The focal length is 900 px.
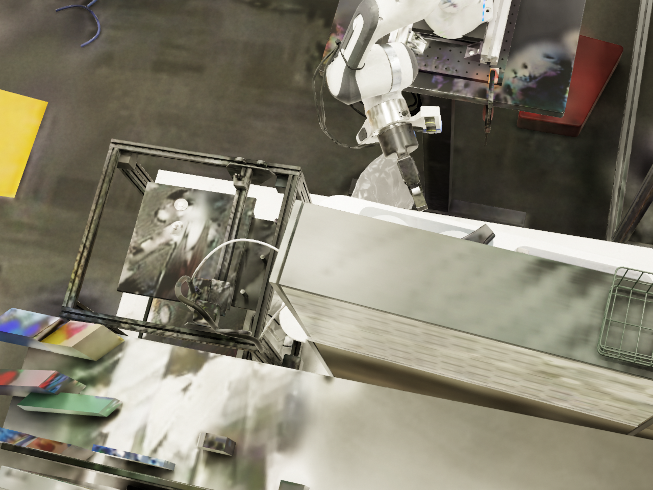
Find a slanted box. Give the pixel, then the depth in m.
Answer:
(15, 386), 1.601 m

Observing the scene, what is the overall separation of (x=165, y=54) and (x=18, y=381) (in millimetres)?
2130

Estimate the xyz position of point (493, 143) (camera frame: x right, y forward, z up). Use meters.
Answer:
(0.593, 3.211, 0.361)

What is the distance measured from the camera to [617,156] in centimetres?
311.5

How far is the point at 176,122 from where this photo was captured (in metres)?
3.388

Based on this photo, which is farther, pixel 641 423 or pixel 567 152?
pixel 567 152

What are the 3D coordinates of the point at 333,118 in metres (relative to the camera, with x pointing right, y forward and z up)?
(0.025, 3.317, 0.464)

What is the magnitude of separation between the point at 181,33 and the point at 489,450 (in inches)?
94.73

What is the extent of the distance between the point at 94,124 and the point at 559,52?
192.4 centimetres

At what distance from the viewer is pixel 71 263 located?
324.9 cm

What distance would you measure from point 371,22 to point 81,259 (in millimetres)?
738

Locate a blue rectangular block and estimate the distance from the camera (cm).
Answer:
(155, 462), 159.2 cm

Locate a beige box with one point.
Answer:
(91, 343)

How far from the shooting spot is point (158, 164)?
333.9 cm

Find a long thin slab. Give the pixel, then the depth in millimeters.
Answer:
(137, 475), 1265 millimeters

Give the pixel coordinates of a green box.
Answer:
(84, 400)

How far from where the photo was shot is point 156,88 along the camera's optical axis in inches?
135.68

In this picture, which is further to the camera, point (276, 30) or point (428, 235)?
point (276, 30)

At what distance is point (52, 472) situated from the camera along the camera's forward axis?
1.679m

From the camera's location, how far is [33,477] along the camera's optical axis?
1.228 meters

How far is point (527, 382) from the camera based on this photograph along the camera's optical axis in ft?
4.831

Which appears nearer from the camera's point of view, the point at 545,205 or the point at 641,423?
the point at 641,423
